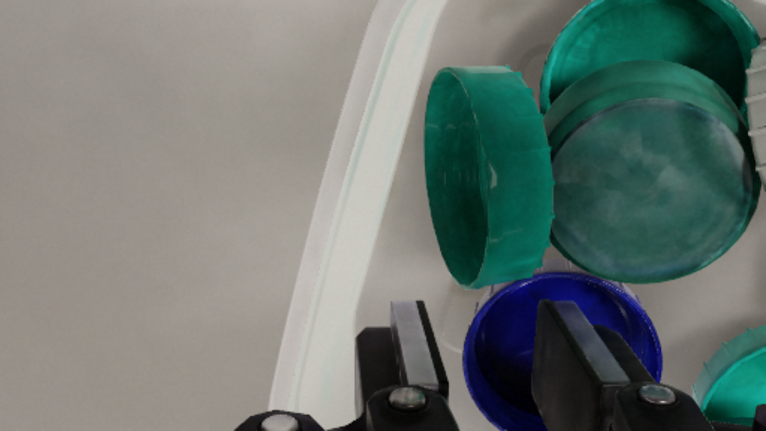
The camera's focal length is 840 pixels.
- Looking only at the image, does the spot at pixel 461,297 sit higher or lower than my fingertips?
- higher
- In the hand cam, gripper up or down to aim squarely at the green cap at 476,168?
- up
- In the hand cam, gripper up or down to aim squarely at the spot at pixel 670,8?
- up
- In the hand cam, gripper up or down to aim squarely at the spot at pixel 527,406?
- down
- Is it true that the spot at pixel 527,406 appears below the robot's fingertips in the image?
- yes
